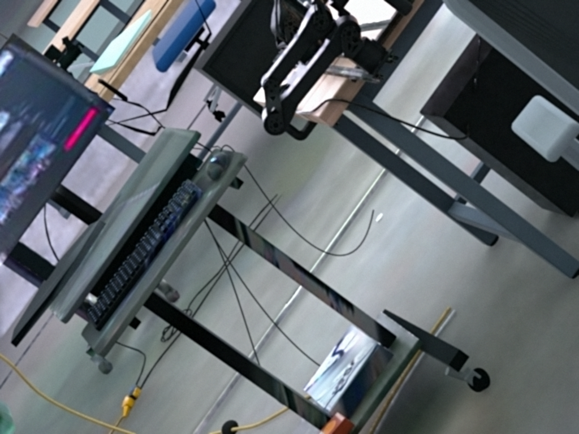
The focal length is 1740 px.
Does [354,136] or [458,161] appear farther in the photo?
[458,161]

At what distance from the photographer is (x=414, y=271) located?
5504 millimetres

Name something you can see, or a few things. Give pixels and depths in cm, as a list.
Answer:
- keyboard [111, 302]: 438.6 cm
- mouse [221, 159]: 434.1 cm

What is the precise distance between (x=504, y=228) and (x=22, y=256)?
4.554ft

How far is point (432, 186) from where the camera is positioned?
197.42 inches

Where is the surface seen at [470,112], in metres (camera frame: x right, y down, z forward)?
(0.479, -0.277, 4.592)

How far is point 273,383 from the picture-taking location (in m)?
4.758

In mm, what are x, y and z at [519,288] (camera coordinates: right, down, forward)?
(629, 195, 4744)

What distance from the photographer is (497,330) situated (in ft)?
15.404

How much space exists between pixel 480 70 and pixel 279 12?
1.820 ft

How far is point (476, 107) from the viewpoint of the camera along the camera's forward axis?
4594mm

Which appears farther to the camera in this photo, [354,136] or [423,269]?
[423,269]

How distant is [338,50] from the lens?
3917 mm

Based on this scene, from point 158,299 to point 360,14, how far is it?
0.930 meters

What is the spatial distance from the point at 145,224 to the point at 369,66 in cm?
94.0

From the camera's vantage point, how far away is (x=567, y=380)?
13.706ft

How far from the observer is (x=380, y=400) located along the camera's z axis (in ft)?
15.369

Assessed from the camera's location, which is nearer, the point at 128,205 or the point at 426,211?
the point at 128,205
